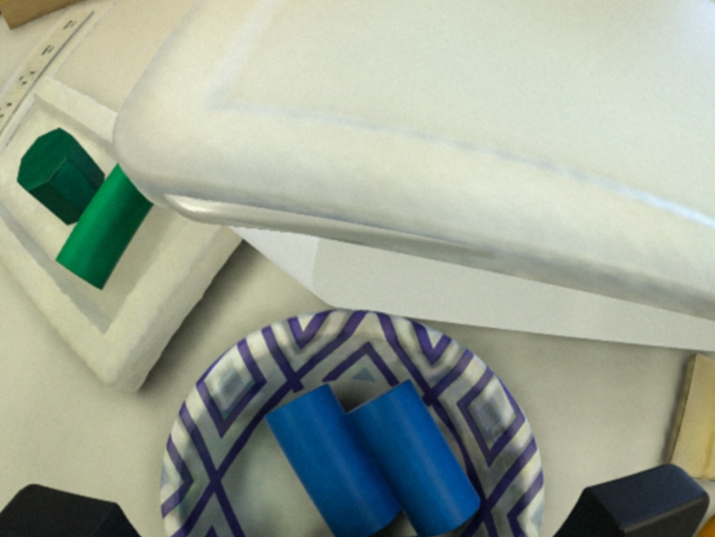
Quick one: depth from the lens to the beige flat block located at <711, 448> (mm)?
approximately 153 millimetres
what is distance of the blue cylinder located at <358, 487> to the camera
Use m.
approximately 0.133 metres
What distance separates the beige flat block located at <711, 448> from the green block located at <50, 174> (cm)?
approximately 38.5 centimetres
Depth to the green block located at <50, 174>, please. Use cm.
approximately 15.9 centimetres
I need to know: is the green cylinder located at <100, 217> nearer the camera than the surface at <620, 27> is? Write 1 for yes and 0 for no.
0
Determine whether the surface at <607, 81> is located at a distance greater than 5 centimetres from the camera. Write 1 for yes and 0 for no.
1
